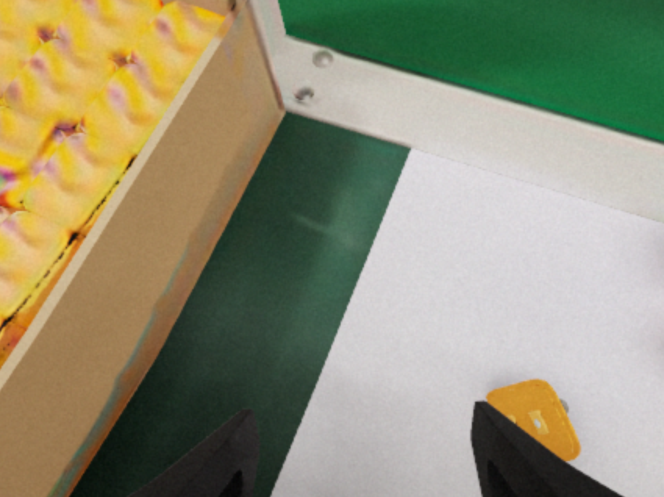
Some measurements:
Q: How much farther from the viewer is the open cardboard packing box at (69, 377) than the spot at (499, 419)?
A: 1.9in
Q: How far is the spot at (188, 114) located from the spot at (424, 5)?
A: 7.0in
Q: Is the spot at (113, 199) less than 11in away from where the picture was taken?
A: Yes
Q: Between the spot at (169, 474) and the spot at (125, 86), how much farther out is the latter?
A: 3.2in
